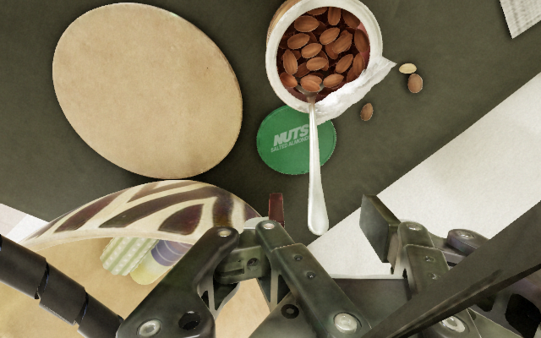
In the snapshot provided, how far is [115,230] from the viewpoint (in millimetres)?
179

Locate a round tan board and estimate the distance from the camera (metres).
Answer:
(145, 79), 0.269 metres

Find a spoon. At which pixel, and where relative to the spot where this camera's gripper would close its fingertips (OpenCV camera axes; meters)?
[316,198], offset (0.005, -0.001, 0.042)

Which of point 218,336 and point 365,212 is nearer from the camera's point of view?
point 365,212

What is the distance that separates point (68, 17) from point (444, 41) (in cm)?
33.8

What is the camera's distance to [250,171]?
0.344 metres

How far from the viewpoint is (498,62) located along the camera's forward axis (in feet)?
0.887

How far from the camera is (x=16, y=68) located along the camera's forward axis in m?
0.270

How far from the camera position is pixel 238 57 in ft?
0.873

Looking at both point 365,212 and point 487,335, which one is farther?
point 365,212

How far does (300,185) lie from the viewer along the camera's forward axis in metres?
0.358

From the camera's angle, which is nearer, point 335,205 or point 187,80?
point 187,80

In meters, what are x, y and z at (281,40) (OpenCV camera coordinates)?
(0.009, -0.099, 0.218)

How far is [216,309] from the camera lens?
0.105 metres

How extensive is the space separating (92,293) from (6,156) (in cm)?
19.2

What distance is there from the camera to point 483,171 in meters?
0.273

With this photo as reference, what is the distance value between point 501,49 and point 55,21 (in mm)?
407

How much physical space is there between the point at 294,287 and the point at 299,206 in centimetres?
30.0

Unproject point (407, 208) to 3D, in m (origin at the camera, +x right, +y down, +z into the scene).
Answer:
(0.156, 0.045, 0.319)
